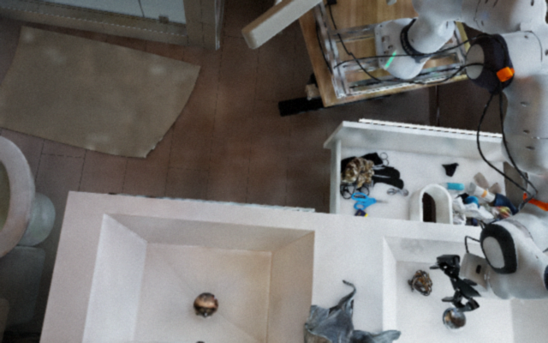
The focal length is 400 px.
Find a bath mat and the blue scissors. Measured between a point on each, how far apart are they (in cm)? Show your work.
Bath mat: pixel (58, 70), depth ≈ 197.1 cm
Blue scissors: pixel (372, 201), depth ≈ 138.3 cm
Gap across the image ≈ 154.1 cm
Depth gap = 197.1 - 138.3 = 58.8 cm
Straight-line distance = sqrt(gap across the image^2 + depth gap^2) = sqrt(154.1^2 + 58.8^2) = 164.9 cm
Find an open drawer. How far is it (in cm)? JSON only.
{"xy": [357, 141], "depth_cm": 136.5}
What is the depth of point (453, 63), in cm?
139.7
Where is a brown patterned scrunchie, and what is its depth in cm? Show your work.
Pixel: (362, 165)
Opposite edges: (355, 180), (362, 157)
Apparent size = sqrt((362 - 355)^2 + (180 - 157)^2) = 24 px
Actual size ≈ 8.5 cm
Distance from the camera = focal length * actual size / apparent size = 400 * 8.5 / 24 = 141.7 cm
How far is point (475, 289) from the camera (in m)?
0.937
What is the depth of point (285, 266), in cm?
112.4
